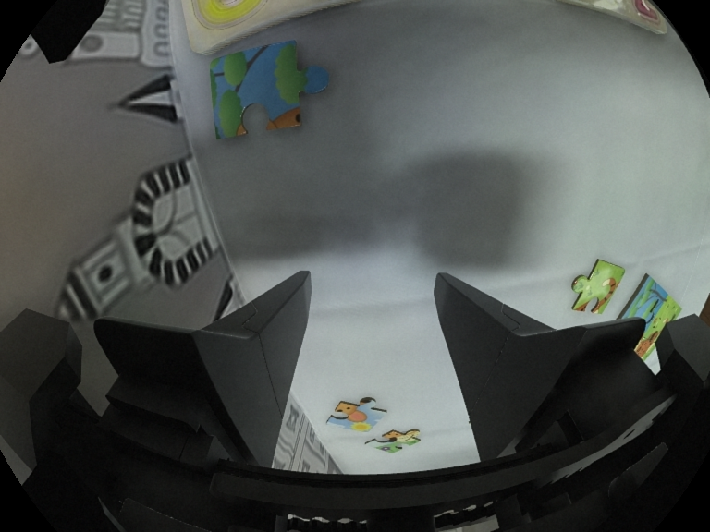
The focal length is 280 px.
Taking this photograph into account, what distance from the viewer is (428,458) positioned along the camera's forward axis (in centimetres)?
26.5

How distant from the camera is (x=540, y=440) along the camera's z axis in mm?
44

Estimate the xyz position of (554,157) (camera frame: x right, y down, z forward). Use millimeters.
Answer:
(102, -56, 108)

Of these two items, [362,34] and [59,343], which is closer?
[59,343]

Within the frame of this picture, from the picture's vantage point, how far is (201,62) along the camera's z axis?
92mm

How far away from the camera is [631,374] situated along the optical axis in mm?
34

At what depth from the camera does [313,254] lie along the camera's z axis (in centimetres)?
14.0

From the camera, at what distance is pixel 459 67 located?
93 millimetres

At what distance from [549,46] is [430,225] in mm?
117

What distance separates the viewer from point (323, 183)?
0.122 meters

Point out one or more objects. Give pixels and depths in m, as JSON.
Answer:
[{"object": "leopard picture puzzle board", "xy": [646, 297], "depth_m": 0.144}]

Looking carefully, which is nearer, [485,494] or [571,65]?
[485,494]

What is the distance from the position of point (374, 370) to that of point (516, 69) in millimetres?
198

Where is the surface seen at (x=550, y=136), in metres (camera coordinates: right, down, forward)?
(0.098, -0.065, 0.103)

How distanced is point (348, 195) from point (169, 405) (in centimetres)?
10.9

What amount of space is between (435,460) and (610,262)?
0.944 ft

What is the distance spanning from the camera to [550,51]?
81 mm
